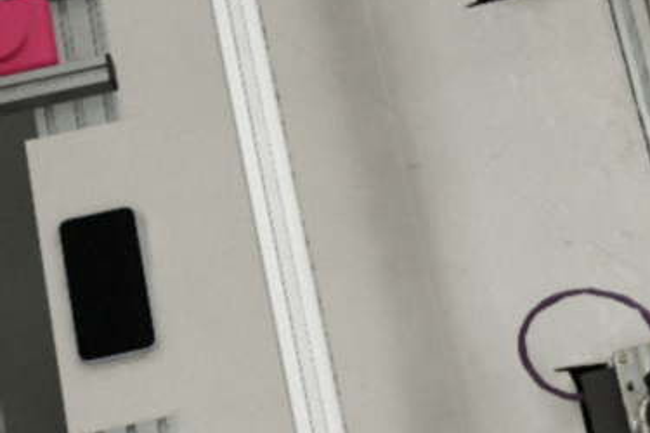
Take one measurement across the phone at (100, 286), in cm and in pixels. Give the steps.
Real size ≈ 8.1 cm
Opposite edges: (67, 292), (149, 278)
Size in pixels = sqrt((149 - 67)^2 + (292 - 278)^2) = 83 px
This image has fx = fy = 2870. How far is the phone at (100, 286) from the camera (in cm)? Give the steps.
Distance = focal length * real size / size in pixels = 2870 * 8.1 / 83 = 280.1 cm
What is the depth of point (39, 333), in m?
3.659
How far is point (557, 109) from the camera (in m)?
2.932
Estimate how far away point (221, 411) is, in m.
2.808
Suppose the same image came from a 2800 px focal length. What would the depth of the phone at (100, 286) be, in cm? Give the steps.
Distance = focal length * real size / size in pixels = 2800 * 8.1 / 83 = 273.3 cm
